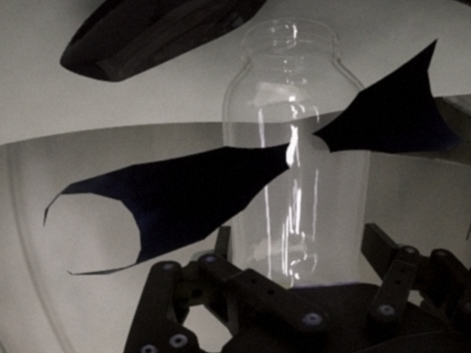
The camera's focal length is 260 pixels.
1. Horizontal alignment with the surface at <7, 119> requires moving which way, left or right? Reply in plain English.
To line up with the surface at <7, 119>, the gripper must shift left.
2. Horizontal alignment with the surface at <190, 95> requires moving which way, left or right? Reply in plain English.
To line up with the surface at <190, 95>, the gripper must shift left.
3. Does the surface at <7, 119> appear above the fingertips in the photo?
Yes.
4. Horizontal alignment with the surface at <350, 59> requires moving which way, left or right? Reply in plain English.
To line up with the surface at <350, 59>, the gripper must shift right.
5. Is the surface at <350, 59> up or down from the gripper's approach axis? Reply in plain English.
To aim directly at the surface at <350, 59>, the end effector must shift, in its own frame, up.
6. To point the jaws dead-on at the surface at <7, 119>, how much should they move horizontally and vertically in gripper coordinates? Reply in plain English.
To center the surface at <7, 119> on the tool axis, the gripper moves 312 mm left and 104 mm up.
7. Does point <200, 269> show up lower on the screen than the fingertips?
Yes.
